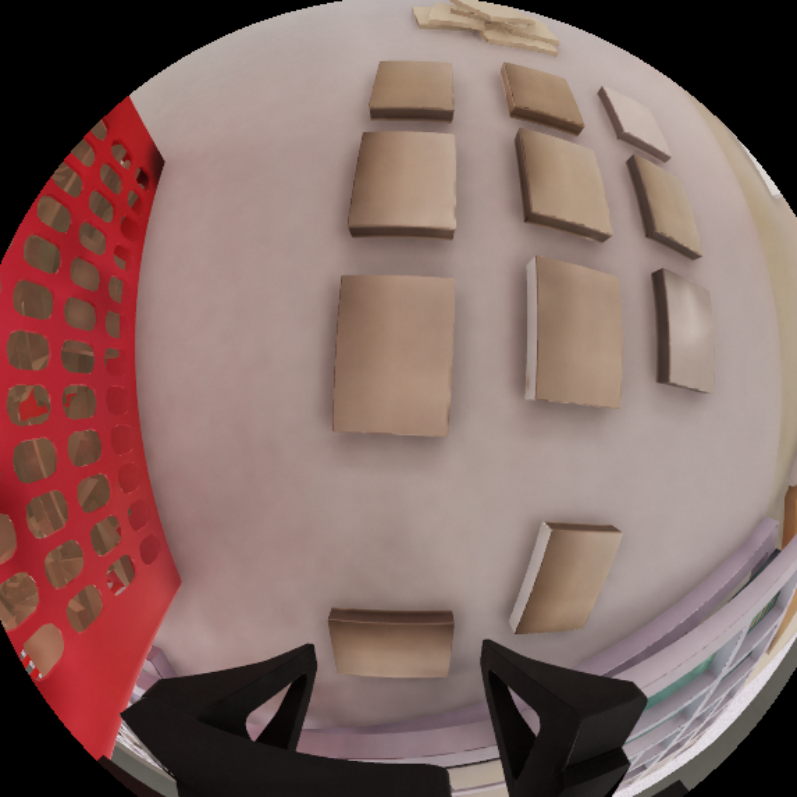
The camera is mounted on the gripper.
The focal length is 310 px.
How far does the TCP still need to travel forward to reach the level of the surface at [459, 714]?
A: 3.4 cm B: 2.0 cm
B
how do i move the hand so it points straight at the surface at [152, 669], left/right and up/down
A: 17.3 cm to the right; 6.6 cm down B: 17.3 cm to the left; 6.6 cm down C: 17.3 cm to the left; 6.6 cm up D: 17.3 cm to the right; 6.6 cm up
B
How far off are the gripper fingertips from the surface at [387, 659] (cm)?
0.9 cm.
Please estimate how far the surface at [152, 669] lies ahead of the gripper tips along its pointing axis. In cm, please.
0.9 cm.
